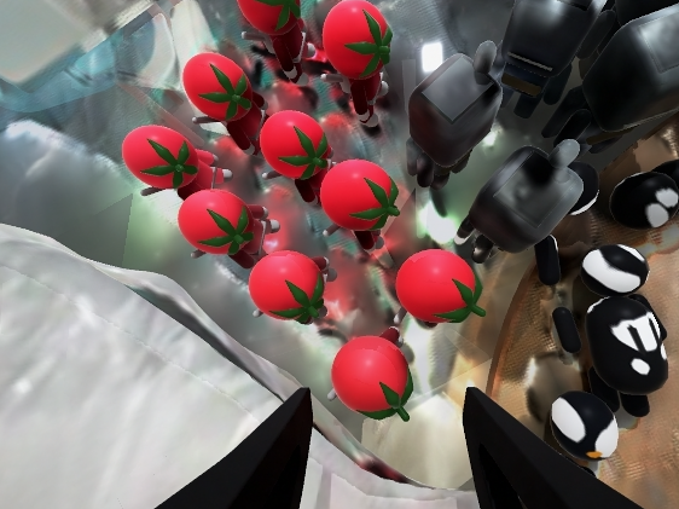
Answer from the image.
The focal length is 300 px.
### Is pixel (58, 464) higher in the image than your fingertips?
No.

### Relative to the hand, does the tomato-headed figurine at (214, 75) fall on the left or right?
It's left for the tomato-headed figurine at (214, 75).

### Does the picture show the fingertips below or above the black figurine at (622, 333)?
The fingertips appear below the black figurine at (622, 333) in the picture.

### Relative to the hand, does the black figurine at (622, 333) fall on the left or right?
It's right for the black figurine at (622, 333).

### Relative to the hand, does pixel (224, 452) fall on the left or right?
It's left for pixel (224, 452).

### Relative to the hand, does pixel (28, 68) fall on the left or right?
It's left for pixel (28, 68).

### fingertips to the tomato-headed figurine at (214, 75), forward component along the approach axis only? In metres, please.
The tomato-headed figurine at (214, 75) is 0.067 m ahead.

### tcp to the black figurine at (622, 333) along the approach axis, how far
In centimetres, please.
I'd say 1.4 cm.

